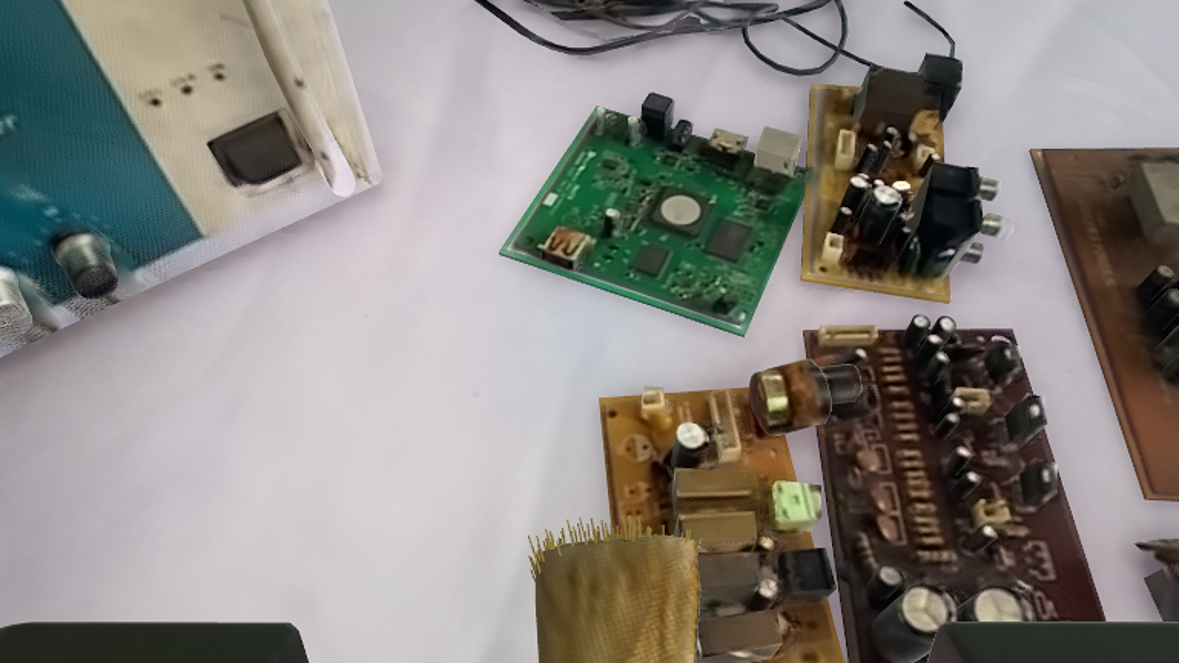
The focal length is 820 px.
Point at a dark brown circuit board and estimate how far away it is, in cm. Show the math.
Location: (928, 450)
Edge pixels: (827, 511), (1051, 448)
Size in pixels = √((1051 − 827)² + (511 − 448)²) = 233 px
True size ≈ 7.9 cm
Depth = focal length × true size ÷ size in pixels = 820 × 7.9 ÷ 233 = 27.8 cm
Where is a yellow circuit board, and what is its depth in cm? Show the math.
Location: (855, 181)
Edge pixels: (806, 171), (1000, 181)
Size in pixels = √((1000 − 806)² + (181 − 171)²) = 194 px
True size ≈ 7.3 cm
Depth = focal length × true size ÷ size in pixels = 820 × 7.3 ÷ 194 = 30.9 cm
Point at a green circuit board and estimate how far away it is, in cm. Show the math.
Location: (708, 227)
Edge pixels: (557, 163), (785, 241)
Size in pixels = √((785 − 557)² + (241 − 163)²) = 241 px
True size ≈ 10.0 cm
Depth = focal length × true size ÷ size in pixels = 820 × 10.0 ÷ 241 = 34.0 cm
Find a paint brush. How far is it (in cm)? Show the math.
Location: (648, 587)
Edge pixels: (536, 589), (699, 589)
Size in pixels = 699 − 536 = 163 px
True size ≈ 3.2 cm
Depth = focal length × true size ÷ size in pixels = 820 × 3.2 ÷ 163 = 16.1 cm
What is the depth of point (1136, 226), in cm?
30.6
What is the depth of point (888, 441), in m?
0.272
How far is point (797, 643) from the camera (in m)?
0.237
